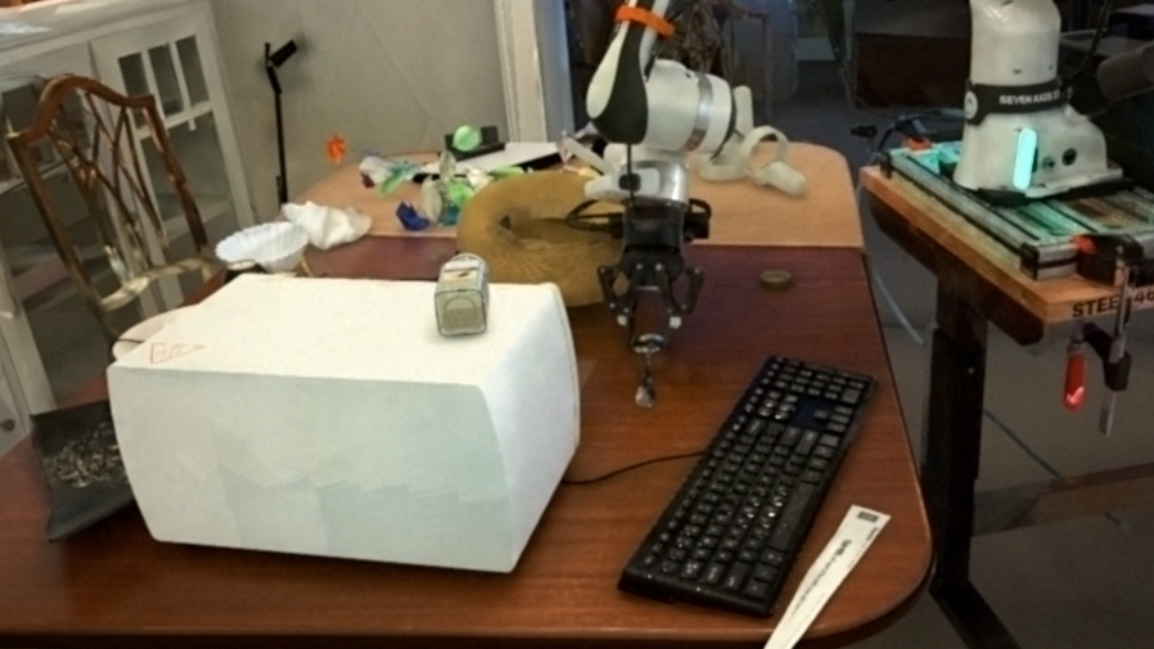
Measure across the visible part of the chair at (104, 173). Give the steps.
True size ≈ 45.8 cm
Edge pixels: (61, 76), (152, 279)
Size in pixels = sqrt((152 - 61)^2 + (279 - 76)^2) = 222 px
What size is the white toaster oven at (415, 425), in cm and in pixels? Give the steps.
True size ≈ 42.2 cm
Edge pixels: (113, 416), (579, 430)
Size in pixels = sqrt((579 - 113)^2 + (430 - 416)^2) = 466 px
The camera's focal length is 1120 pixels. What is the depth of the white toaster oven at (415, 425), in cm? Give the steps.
Depth = focal length * true size / size in pixels = 1120 * 42.2 / 466 = 101.4 cm
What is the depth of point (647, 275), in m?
1.41
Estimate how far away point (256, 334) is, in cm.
101.5
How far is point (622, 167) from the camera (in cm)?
141.6
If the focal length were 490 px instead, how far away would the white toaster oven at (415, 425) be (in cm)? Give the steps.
Depth = focal length * true size / size in pixels = 490 * 42.2 / 466 = 44.4 cm
